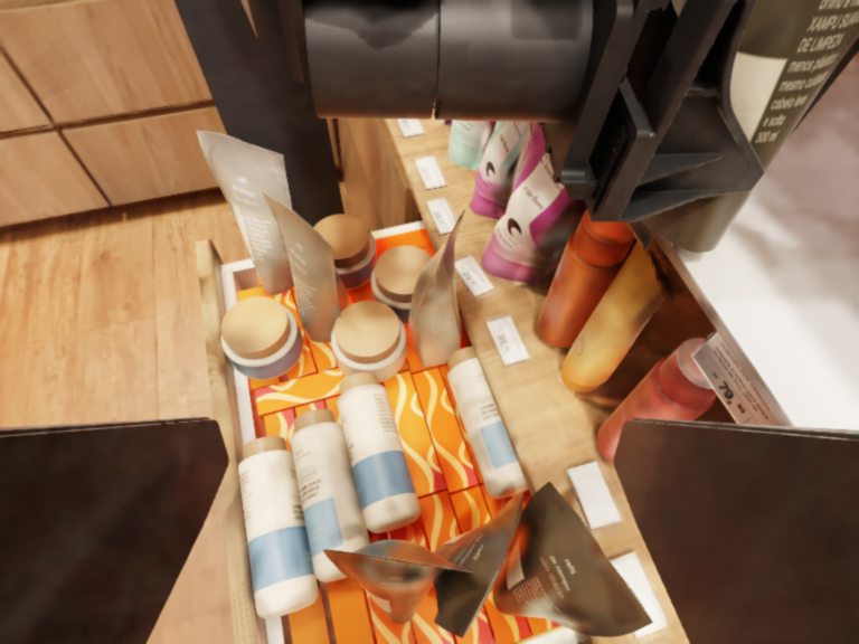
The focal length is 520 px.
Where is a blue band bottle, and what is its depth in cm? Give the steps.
Position in the image: (285, 521)
Edges: (259, 452), (289, 612)
Size in the image = √((289 - 259)² + (612 - 452)²) = 163 px
True size ≈ 15.1 cm
Depth = focal length × true size / size in the image = 520 × 15.1 / 163 = 48.2 cm
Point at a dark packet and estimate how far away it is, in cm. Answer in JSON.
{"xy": [470, 553], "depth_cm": 39.3}
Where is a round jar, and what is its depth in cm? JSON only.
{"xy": [393, 362], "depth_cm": 60.7}
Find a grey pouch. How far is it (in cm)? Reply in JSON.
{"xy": [307, 270], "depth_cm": 54.3}
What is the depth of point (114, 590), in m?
0.067
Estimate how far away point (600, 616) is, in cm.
36.6
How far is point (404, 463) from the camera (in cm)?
54.7
